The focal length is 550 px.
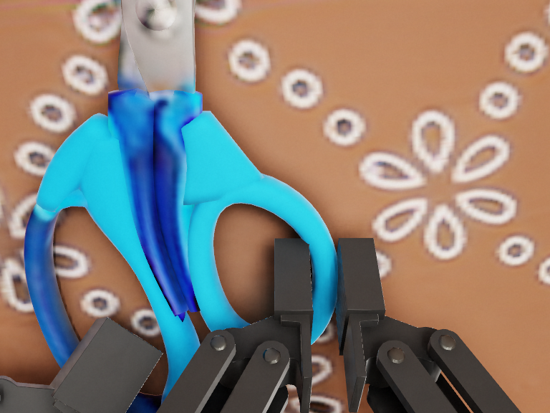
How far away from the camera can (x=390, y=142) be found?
127 millimetres

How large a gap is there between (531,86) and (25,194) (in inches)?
4.67

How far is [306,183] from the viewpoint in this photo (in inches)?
5.11

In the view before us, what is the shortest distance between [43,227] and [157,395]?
56 millimetres

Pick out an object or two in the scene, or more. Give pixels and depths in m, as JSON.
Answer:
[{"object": "blue handled scissors", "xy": [122, 176], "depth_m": 0.116}]

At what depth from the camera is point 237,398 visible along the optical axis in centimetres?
9.7

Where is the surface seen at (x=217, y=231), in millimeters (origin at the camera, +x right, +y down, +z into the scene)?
(-14, 6, 133)

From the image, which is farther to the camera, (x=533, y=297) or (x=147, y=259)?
(x=533, y=297)

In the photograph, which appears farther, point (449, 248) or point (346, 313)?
point (449, 248)

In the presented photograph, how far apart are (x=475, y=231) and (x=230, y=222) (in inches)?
2.40

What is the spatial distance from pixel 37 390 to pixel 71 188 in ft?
0.143

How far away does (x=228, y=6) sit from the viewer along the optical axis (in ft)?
0.377

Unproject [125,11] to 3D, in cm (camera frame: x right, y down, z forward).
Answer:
(-2.9, -3.8, 10.6)

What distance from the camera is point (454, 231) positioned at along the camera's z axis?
0.447 ft

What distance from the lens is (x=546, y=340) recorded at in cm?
14.9

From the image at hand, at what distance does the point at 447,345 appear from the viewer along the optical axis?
104mm

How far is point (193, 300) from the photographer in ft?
0.418
